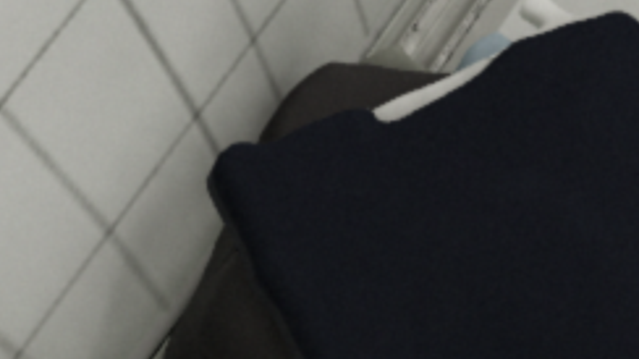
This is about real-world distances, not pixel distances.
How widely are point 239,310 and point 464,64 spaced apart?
0.626 feet

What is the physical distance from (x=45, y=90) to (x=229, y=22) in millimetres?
150

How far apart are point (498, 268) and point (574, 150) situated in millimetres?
76

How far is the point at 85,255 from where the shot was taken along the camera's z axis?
33.66 inches

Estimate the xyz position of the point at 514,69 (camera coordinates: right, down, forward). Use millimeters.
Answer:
(106, -60, 846)

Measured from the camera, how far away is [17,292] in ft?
2.668

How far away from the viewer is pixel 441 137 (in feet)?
2.738

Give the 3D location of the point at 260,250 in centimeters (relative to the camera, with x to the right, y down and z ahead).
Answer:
(-3.1, 3.7, 82.3)

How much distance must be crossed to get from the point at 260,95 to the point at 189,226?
9.2 cm

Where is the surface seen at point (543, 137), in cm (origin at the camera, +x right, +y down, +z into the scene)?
(11.8, -2.2, 82.3)

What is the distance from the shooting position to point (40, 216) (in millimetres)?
793

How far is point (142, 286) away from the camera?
937 millimetres

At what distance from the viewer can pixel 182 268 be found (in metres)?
0.971

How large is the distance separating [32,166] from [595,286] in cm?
29.1

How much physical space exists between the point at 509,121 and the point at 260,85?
0.558 feet

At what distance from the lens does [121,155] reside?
0.831 meters

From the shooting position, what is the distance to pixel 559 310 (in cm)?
79.3

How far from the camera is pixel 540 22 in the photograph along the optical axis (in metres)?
0.878
